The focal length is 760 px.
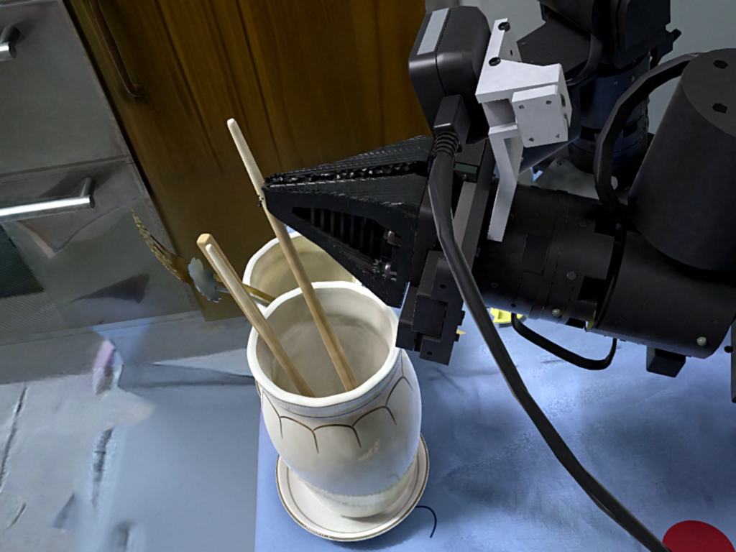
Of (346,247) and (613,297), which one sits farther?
(346,247)

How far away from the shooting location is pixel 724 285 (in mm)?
299

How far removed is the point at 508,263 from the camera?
31.0 cm

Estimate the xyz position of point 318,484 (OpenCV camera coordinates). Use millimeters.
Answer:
(-30, 124, 447)

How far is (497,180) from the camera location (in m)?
0.327

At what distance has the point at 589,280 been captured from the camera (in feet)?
1.037

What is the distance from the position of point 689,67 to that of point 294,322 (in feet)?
0.863

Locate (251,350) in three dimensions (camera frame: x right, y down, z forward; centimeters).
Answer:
(-6.4, 4.1, 41.5)

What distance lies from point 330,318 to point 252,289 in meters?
0.067

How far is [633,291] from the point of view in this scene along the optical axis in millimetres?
304

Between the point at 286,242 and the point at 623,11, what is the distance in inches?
9.21

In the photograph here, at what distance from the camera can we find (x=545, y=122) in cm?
25.2

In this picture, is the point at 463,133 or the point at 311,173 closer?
the point at 463,133

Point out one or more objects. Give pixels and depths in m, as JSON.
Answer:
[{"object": "silver flower shaped spoon", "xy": [203, 282], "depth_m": 0.460}, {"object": "beige chopstick", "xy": [290, 369], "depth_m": 0.432}, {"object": "gold fork", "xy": [178, 272], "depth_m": 0.452}]

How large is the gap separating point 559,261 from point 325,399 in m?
0.147

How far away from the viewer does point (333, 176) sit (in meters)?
0.336

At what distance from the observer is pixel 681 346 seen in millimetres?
314
